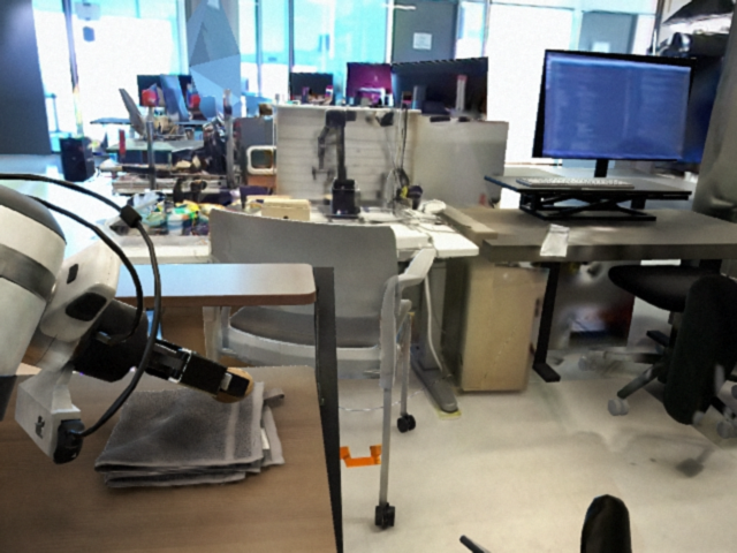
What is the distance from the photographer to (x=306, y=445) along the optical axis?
0.661 m

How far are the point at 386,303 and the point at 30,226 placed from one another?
1024 mm

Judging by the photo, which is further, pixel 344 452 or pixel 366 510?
pixel 344 452

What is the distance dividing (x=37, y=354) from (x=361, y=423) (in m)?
1.610

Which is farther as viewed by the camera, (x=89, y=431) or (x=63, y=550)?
(x=63, y=550)

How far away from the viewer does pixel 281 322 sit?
5.276ft

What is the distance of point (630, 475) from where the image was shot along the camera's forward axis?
5.923 feet

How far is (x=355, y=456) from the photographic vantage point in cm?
183.3

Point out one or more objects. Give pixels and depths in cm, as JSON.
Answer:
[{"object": "chair", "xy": [378, 298], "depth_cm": 141.8}, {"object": "grey towel", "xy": [164, 440], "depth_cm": 61.0}]

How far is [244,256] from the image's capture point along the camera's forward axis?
141.6 centimetres

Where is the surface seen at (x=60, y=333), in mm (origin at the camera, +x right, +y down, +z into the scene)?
(-258, 48, 488)

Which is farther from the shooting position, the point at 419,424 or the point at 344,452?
the point at 419,424

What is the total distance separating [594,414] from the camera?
214.9cm

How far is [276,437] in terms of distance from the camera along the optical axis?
66.9 centimetres

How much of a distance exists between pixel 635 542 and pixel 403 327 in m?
0.827

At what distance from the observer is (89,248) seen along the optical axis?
1.684 feet

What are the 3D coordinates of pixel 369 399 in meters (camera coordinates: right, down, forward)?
(0.002, 0.458, 2.180)

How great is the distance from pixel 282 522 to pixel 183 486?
0.379 feet
